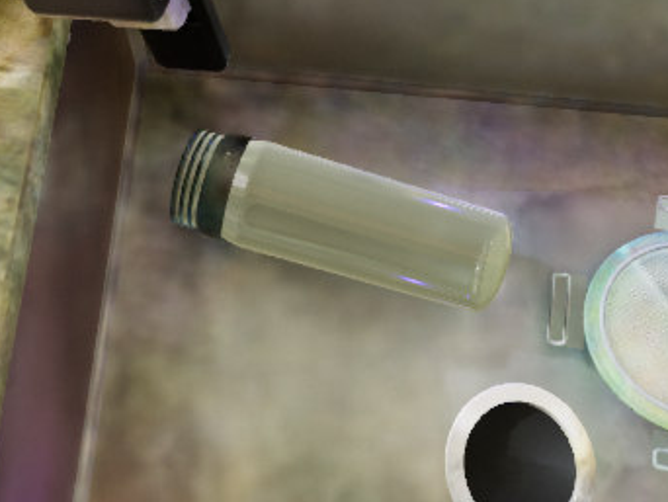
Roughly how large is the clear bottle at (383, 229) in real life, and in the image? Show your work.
Real span ≈ 20.3 cm
Edge pixels: (176, 173), (507, 264)
Span in pixels = √((507 − 176)² + (264 − 173)²) = 343 px
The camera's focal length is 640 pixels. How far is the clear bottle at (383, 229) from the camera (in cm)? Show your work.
Depth = focal length × real span / span in pixels = 640 × 20.3 / 343 = 37.9 cm
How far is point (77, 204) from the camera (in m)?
0.322
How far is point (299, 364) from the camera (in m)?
0.406
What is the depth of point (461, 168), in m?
0.486
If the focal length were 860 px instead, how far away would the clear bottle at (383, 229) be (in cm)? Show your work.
Depth = focal length × real span / span in pixels = 860 × 20.3 / 343 = 50.9 cm
